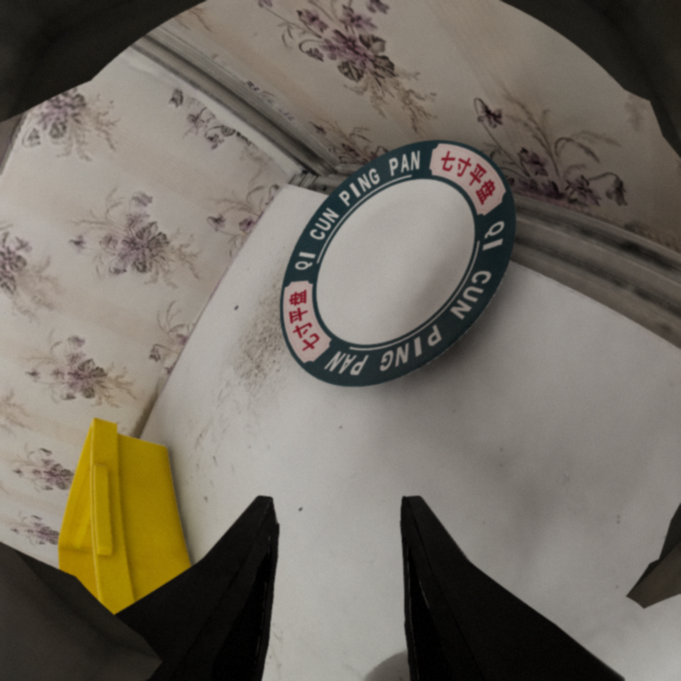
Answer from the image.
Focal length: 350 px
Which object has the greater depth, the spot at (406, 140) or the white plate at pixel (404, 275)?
The spot at (406, 140).

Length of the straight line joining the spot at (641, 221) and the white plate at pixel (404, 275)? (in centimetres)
16.5 cm.

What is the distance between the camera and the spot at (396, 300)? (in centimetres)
20.8 cm.

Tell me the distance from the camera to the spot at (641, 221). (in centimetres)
15.6 cm.

